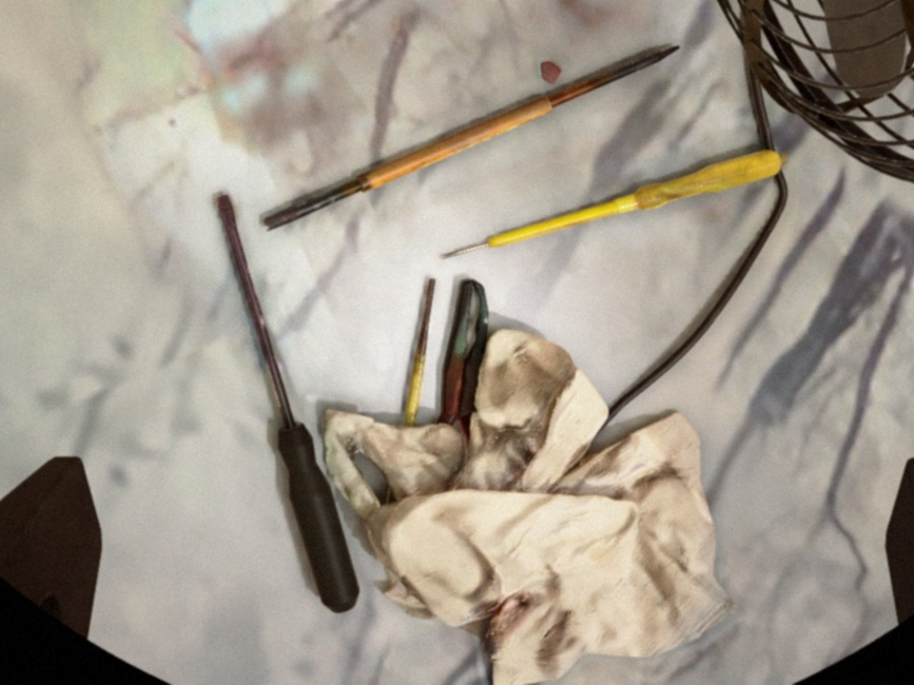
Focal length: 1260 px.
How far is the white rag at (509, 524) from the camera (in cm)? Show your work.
Real span ≈ 22.8 cm
Endpoints: (387, 582), (698, 437)
Span in pixels = √((698 - 387)² + (582 - 437)²) = 343 px
Depth = focal length · real span / span in pixels = 1260 · 22.8 / 343 = 83.8 cm
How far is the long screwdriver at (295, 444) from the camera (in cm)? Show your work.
Real span ≈ 26.1 cm
Endpoints: (224, 195), (344, 612)
Span in pixels = √((344 - 224)² + (612 - 195)²) = 434 px
Depth = focal length · real span / span in pixels = 1260 · 26.1 / 434 = 75.8 cm
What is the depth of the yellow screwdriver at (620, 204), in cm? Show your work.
Real span ≈ 23.6 cm
Endpoints: (439, 257), (787, 157)
Span in pixels = √((787 - 439)² + (257 - 157)²) = 362 px
Depth = focal length · real span / span in pixels = 1260 · 23.6 / 362 = 82.1 cm
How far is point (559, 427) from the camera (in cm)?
77.2
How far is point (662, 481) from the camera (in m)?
0.829
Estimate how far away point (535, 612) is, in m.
0.797
